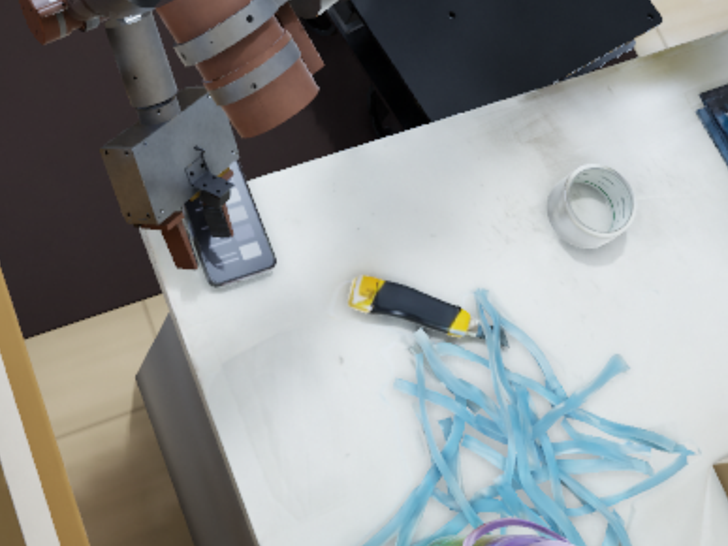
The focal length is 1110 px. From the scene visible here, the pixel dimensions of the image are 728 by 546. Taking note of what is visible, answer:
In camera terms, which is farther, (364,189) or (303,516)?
(364,189)

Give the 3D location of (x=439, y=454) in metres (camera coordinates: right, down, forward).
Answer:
(0.078, 0.192, 1.224)

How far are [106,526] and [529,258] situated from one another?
34.59 inches

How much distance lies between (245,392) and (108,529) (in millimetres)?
726

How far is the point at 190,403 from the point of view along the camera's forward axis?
146.0 cm

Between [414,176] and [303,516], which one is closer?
[303,516]

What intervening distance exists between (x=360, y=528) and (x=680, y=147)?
624 mm

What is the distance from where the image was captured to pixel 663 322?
4.464ft

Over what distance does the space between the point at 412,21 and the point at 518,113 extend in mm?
447

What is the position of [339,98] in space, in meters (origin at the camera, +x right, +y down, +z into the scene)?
(-0.046, -0.330, 2.104)

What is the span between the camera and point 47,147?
1.922m

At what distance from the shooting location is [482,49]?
178.4cm

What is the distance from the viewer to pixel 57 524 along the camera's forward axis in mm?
862

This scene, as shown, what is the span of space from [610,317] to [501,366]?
0.519ft

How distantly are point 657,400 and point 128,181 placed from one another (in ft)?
2.184

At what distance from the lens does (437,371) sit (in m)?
1.238

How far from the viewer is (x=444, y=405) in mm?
1236

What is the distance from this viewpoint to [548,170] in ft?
4.500

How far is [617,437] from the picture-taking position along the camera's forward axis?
1306 millimetres

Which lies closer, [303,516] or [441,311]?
[303,516]

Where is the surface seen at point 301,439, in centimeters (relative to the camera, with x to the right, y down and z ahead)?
(-6.7, 17.6, 120.6)
